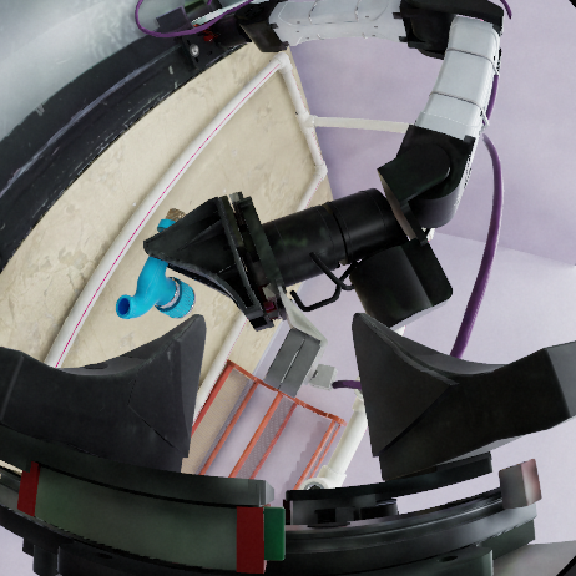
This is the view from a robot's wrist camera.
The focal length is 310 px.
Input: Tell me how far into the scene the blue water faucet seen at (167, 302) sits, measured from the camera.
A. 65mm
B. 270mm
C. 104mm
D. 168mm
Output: B
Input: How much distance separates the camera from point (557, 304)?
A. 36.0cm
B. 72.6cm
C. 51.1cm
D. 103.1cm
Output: B
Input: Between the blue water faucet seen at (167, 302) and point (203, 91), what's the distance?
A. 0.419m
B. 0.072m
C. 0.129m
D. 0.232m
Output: A
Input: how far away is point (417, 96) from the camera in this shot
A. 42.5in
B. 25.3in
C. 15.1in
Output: B
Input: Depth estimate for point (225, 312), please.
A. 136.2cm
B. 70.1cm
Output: B
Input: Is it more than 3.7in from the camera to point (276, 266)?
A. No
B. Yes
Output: B
